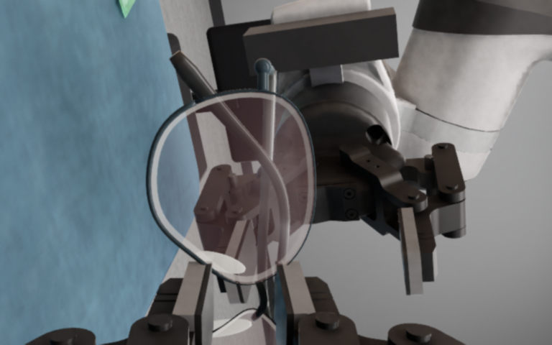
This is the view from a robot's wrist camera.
Input: Tell me how far into the scene the glasses at (257,150) sits, measured from the camera.
Output: About 14.8 cm
Input: Tell me if point (375,121) is farther away than point (287,300).
Output: Yes
Input: Point (434,59) — depth?
Output: About 40.8 cm
Input: Of point (433,141) and point (340,123), which has the smaller depth?
Output: Point (340,123)
Input: Say the depth of point (320,85).
Output: About 35.4 cm
Input: From the camera's point of view, is point (351,28) more than 60 cm away?
Output: No
